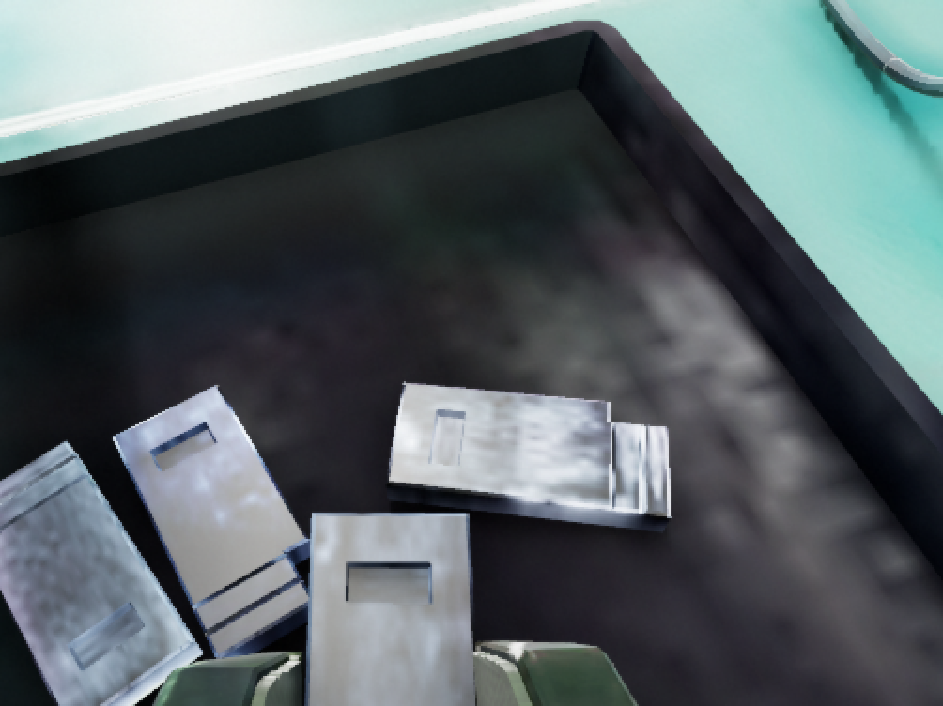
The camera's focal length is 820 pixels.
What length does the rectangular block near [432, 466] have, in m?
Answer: 0.041 m.
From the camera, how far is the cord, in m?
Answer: 0.187 m.
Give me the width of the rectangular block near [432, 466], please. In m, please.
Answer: 0.019 m.
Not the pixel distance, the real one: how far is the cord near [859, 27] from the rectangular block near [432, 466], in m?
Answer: 0.152 m.
